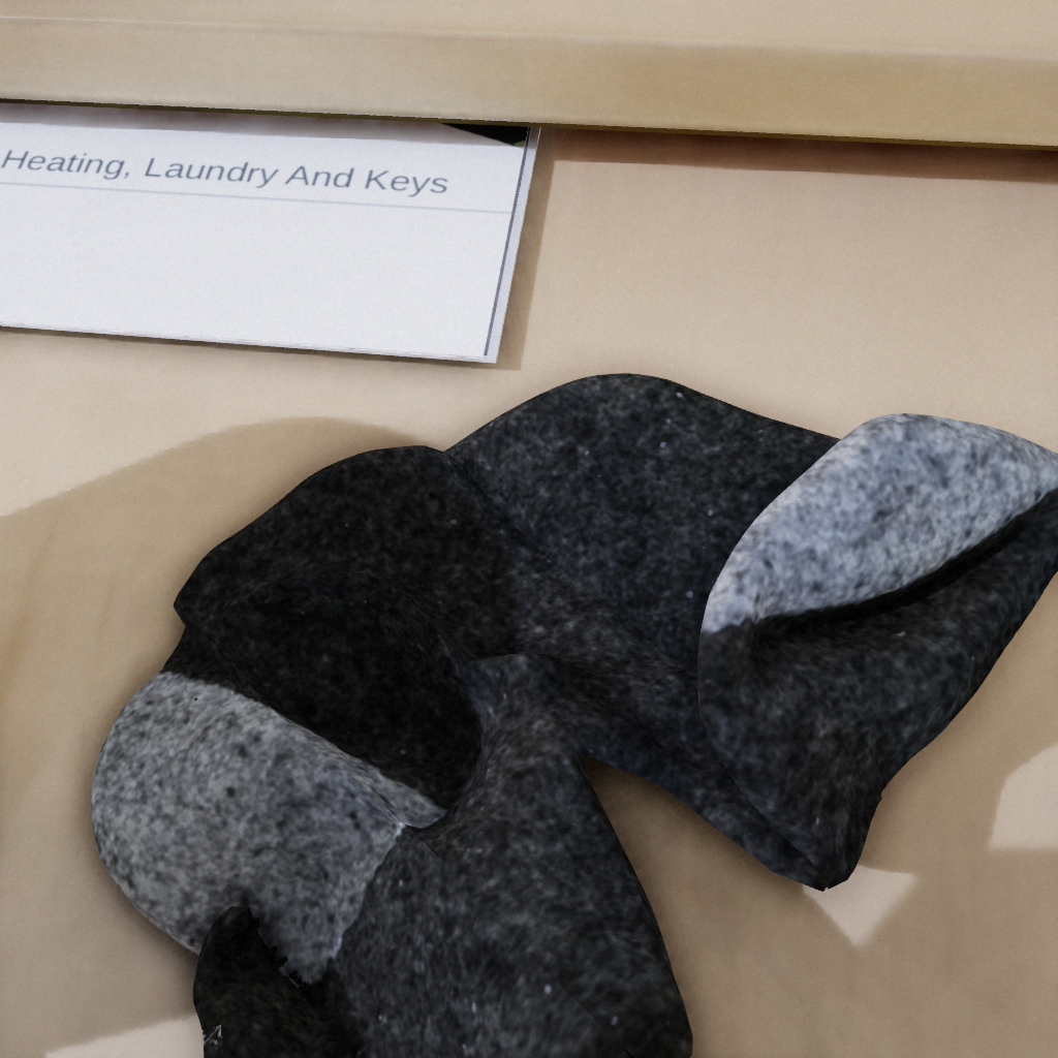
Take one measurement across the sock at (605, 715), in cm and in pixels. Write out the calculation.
Actual size ≈ 11.8 cm
Edge pixels: (117, 715), (956, 715)
Apparent size = 956 − 117 = 839 px
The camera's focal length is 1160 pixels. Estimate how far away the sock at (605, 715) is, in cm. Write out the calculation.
Depth = focal length × actual size ÷ apparent size = 1160 × 11.8 ÷ 839 = 16.3 cm
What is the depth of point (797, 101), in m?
0.205
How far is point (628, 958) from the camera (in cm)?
13.3
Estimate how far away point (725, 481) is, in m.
0.180
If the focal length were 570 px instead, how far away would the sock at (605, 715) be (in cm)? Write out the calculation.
Depth = focal length × actual size ÷ apparent size = 570 × 11.8 ÷ 839 = 8.0 cm
